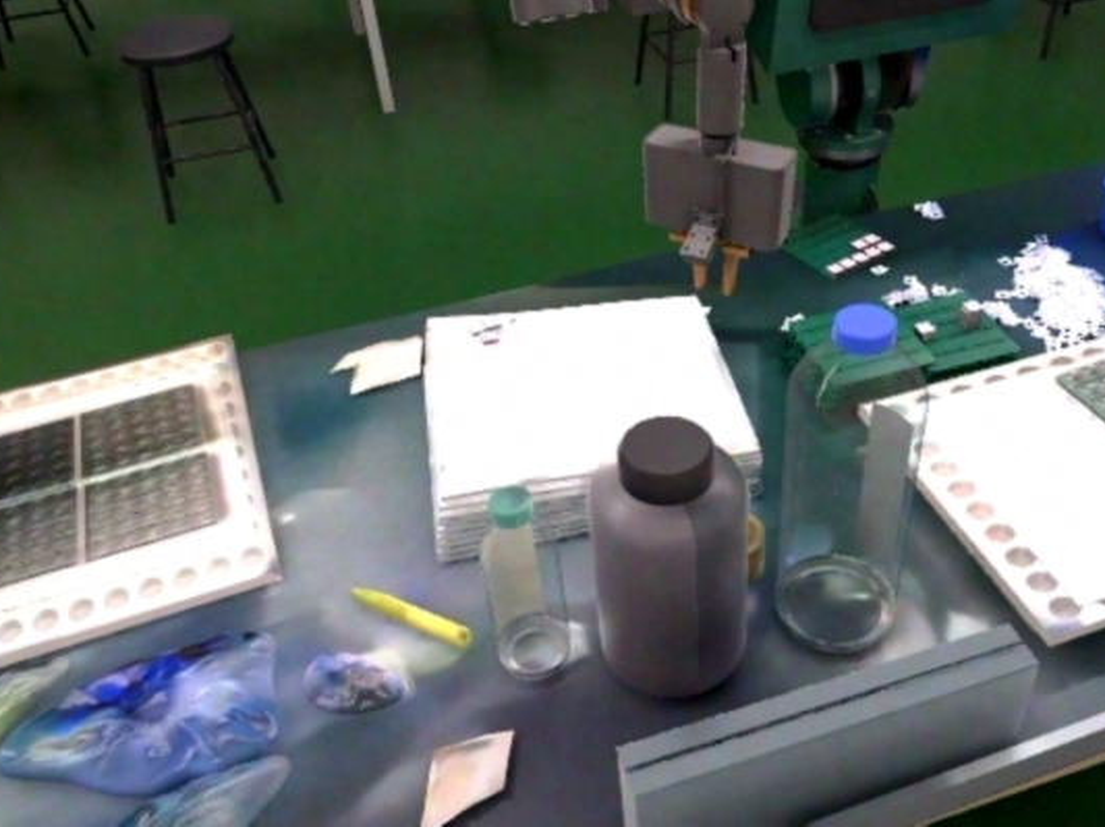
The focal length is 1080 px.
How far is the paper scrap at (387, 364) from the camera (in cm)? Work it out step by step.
Actual span ~ 7.8 cm
Endpoints: (352, 376), (420, 355)
Span in the image = sqrt((420 - 352)**2 + (376 - 355)**2) = 71 px
Distance = focal length * actual span / span in the image = 1080 * 7.8 / 71 = 118.6 cm
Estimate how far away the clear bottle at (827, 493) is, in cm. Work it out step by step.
Actual span ~ 9.5 cm
Endpoints: (781, 489), (911, 502)
Span in the image = sqrt((911 - 781)**2 + (502 - 489)**2) = 131 px
Distance = focal length * actual span / span in the image = 1080 * 9.5 / 131 = 78.3 cm
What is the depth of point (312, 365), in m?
1.23
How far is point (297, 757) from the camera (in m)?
0.84
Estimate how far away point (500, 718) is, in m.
0.86
